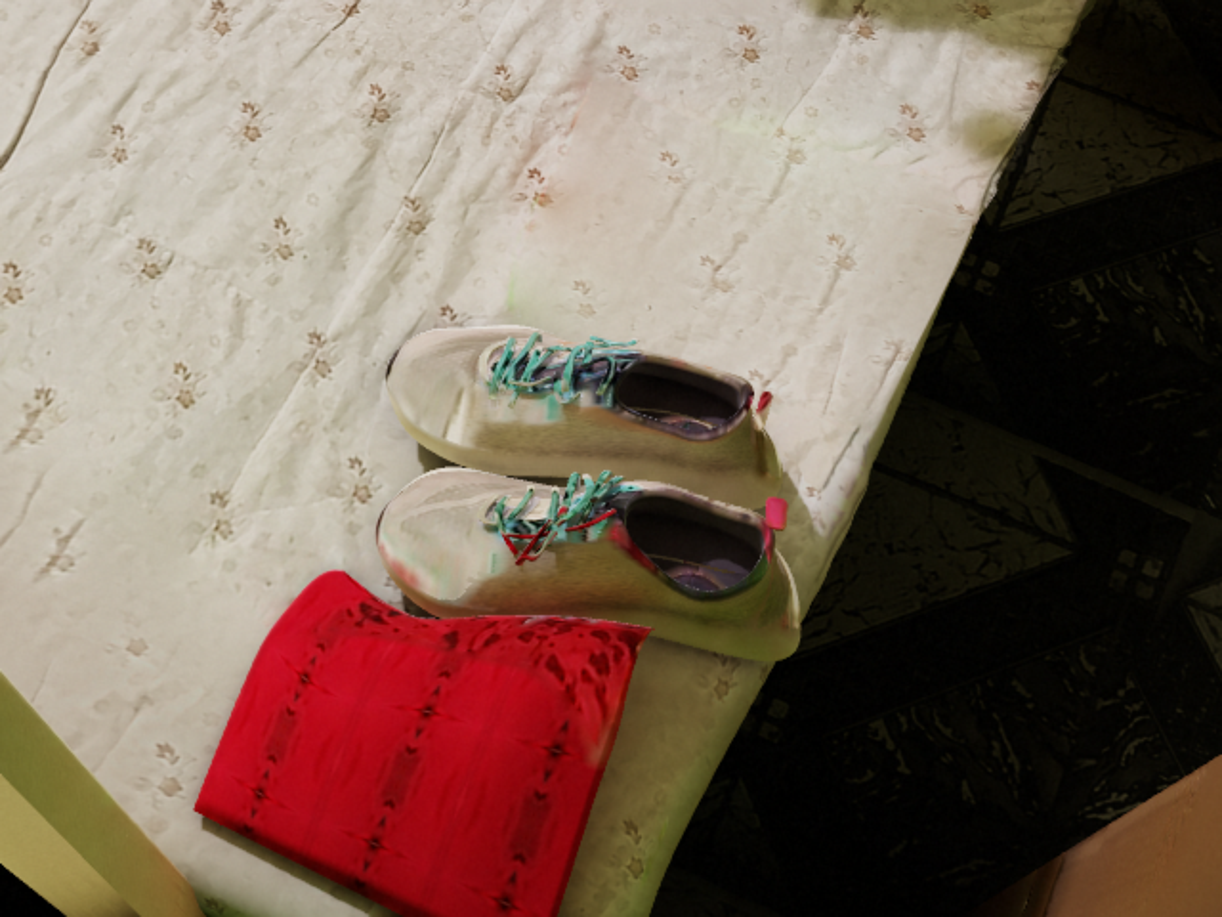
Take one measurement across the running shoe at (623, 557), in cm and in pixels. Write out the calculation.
Real size ≈ 30.1 cm
Edge pixels: (376, 524), (793, 580)
Size in pixels = √((793 - 376)² + (580 - 524)²) = 421 px
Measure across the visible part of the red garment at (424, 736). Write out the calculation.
Real size ≈ 26.6 cm
Edge pixels: (246, 676), (595, 794)
Size in pixels = √((595 - 246)² + (794 - 676)²) = 368 px
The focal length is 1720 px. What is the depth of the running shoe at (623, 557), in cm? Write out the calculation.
Depth = focal length · real size / size in pixels = 1720 · 30.1 / 421 = 123.0 cm
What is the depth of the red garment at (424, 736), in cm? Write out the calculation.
Depth = focal length · real size / size in pixels = 1720 · 26.6 / 368 = 124.3 cm
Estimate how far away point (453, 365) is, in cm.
128.2
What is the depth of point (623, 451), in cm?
126.7
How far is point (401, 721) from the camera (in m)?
1.167
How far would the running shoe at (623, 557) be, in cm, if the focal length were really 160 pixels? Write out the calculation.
Depth = focal length · real size / size in pixels = 160 · 30.1 / 421 = 11.4 cm
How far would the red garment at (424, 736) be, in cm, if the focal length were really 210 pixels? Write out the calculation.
Depth = focal length · real size / size in pixels = 210 · 26.6 / 368 = 15.2 cm
